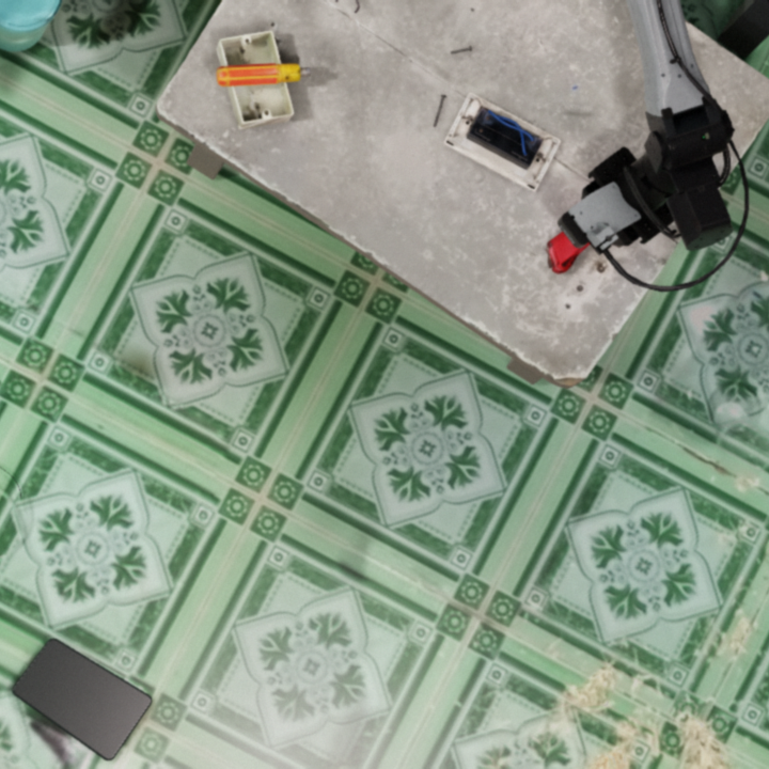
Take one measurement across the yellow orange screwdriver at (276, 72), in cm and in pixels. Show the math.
Real size ≈ 10.9 cm
Opposite edges: (215, 76), (310, 71)
Size in the image = √((310 - 215)² + (76 - 71)²) = 95 px
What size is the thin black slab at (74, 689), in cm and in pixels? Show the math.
Real size ≈ 14.5 cm
Opposite edges: (33, 660), (132, 731)
Size in the image = √((132 - 33)² + (731 - 660)²) = 122 px
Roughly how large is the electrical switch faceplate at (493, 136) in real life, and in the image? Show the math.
Real size ≈ 11.9 cm
Opposite edges: (456, 117), (548, 166)
Size in the image = √((548 - 456)² + (166 - 117)²) = 104 px
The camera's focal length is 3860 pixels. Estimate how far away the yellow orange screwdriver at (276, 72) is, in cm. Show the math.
Distance = focal length · real size / size in the image = 3860 · 10.9 / 95 = 442.9 cm
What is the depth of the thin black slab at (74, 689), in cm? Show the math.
Distance = focal length · real size / size in the image = 3860 · 14.5 / 122 = 458.8 cm
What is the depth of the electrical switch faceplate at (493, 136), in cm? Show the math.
Distance = focal length · real size / size in the image = 3860 · 11.9 / 104 = 441.7 cm
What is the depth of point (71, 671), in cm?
460.2
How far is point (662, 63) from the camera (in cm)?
417.2
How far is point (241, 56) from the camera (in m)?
4.412
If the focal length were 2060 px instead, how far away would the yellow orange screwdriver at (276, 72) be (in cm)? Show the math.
Distance = focal length · real size / size in the image = 2060 · 10.9 / 95 = 236.4 cm
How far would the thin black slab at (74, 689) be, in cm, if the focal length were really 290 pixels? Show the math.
Distance = focal length · real size / size in the image = 290 · 14.5 / 122 = 34.5 cm
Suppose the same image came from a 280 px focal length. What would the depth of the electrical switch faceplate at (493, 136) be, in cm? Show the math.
Distance = focal length · real size / size in the image = 280 · 11.9 / 104 = 32.0 cm
